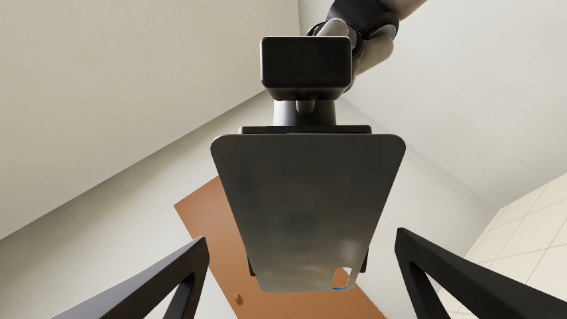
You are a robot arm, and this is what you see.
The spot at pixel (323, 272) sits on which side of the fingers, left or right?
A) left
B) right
B
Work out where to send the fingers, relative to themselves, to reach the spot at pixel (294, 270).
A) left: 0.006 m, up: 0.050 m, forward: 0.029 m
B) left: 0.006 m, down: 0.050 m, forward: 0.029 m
B
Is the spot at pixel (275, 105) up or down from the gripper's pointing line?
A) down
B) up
B
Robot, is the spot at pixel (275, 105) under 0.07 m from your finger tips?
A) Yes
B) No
B
